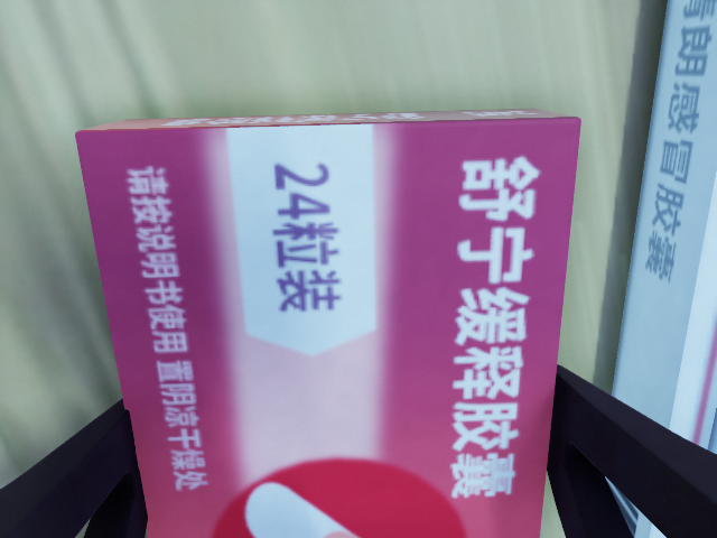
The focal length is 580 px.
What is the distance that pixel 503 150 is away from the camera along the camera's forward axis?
8.7 cm

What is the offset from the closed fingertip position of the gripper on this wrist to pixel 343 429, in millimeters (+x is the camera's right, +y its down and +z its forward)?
(0, 2, -11)

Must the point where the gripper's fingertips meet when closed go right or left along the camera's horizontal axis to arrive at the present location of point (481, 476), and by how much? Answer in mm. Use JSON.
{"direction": "right", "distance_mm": 25}

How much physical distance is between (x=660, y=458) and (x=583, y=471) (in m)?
0.029

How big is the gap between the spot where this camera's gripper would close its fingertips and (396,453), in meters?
0.015

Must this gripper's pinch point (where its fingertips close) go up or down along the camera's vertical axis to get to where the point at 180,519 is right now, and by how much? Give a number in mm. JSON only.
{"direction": "down", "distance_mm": 20}

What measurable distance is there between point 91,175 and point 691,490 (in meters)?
0.090

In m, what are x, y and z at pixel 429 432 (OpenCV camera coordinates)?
(0.013, 0.029, 0.103)

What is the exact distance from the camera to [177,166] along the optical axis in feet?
0.283

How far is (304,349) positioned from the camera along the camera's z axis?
97 millimetres

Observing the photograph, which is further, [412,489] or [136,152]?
[412,489]

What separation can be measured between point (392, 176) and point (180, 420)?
56mm

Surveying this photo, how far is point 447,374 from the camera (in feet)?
0.326

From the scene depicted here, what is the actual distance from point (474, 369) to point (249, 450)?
0.139 feet

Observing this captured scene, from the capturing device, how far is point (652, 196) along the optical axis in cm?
10.7

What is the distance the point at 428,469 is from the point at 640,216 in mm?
63

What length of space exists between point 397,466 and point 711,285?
0.062 metres

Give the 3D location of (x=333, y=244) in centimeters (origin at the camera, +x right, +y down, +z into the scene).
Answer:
(-0.4, -0.4, 9.1)

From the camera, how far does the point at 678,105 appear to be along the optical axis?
0.098 m

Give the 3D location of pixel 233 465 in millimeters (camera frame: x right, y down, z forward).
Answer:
(-23, 36, 104)

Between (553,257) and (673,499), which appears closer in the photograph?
(673,499)

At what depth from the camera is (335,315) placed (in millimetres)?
95

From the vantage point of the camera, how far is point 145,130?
0.085 meters

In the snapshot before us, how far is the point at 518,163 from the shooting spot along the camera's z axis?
0.088 m

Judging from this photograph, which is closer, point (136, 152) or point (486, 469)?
point (136, 152)
